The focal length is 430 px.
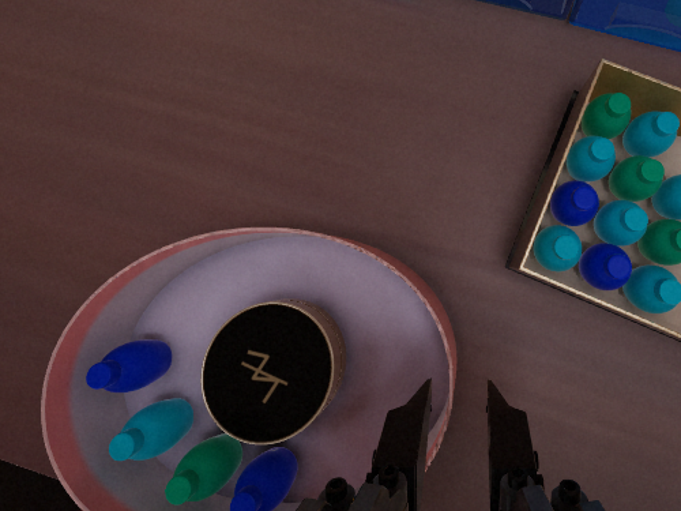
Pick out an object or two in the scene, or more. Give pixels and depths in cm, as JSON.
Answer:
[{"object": "round container", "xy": [258, 379], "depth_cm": 27.6}]

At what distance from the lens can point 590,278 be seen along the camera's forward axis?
21.7cm

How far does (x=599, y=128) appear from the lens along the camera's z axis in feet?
0.696

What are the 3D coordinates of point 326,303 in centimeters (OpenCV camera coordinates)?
(-0.2, 2.5, 29.4)

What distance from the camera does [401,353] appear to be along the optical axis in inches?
10.99

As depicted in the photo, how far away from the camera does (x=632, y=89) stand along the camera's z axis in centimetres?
20.2

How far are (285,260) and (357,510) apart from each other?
20.3 centimetres

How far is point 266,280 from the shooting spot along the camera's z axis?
1.004 ft

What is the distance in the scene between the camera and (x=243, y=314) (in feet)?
0.920

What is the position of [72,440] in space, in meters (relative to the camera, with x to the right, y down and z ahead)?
(-0.124, 0.086, 0.293)

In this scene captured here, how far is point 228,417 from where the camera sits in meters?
0.281

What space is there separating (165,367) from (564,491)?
0.255 meters

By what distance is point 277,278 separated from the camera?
0.997 feet
